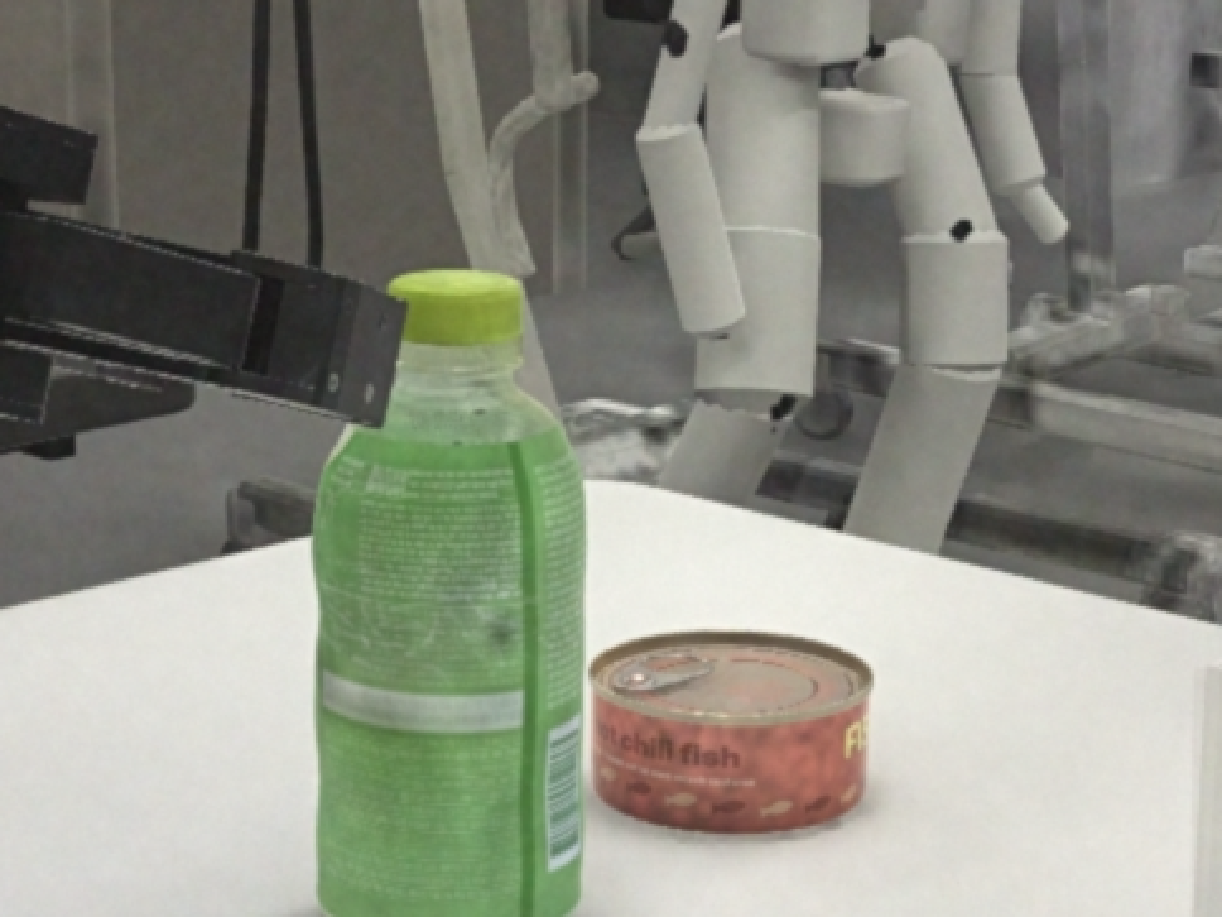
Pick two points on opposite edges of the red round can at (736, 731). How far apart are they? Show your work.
True span ≈ 7.2 cm
Edges: (591, 731), (868, 731)
Span in pixels = 868 − 591 = 277 px
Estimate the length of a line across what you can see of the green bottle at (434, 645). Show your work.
True span ≈ 6.1 cm
Edges: (315, 645), (585, 645)
Span in pixels = 585 − 315 = 270 px
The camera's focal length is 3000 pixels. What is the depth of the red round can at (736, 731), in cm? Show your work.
Distance = focal length × true span / span in pixels = 3000 × 7.2 / 277 = 78.0 cm
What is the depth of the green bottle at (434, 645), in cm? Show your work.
Distance = focal length × true span / span in pixels = 3000 × 6.1 / 270 = 67.8 cm
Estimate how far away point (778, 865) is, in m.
0.748
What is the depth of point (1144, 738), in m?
0.845
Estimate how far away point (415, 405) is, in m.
0.667
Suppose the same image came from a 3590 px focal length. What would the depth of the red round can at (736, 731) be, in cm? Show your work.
Distance = focal length × true span / span in pixels = 3590 × 7.2 / 277 = 93.3 cm
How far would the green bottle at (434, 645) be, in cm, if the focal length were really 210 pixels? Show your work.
Distance = focal length × true span / span in pixels = 210 × 6.1 / 270 = 4.7 cm
